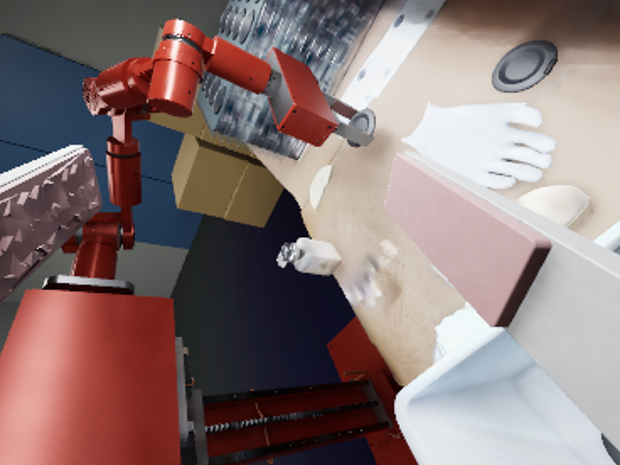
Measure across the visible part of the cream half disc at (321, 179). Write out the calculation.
Physical size ~ 9.5 cm
Endpoints: (311, 204), (328, 165)
Apparent size = sqrt((328 - 311)**2 + (204 - 165)**2) = 43 px
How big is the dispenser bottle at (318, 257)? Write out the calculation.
Physical size ~ 12.0 cm
Endpoints: (281, 250), (341, 262)
Apparent size = sqrt((341 - 281)**2 + (262 - 250)**2) = 61 px
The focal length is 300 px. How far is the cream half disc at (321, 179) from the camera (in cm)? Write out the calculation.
Depth = focal length * physical size / apparent size = 300 * 9.5 / 43 = 66.3 cm
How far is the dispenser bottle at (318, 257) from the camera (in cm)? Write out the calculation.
Depth = focal length * physical size / apparent size = 300 * 12.0 / 61 = 59.0 cm
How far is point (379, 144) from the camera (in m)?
0.564
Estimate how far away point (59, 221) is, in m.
0.077
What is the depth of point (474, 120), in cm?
41.6
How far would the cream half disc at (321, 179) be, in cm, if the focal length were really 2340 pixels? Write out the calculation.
Depth = focal length * physical size / apparent size = 2340 * 9.5 / 43 = 517.0 cm
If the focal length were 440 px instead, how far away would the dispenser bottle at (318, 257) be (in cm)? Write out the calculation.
Depth = focal length * physical size / apparent size = 440 * 12.0 / 61 = 86.6 cm
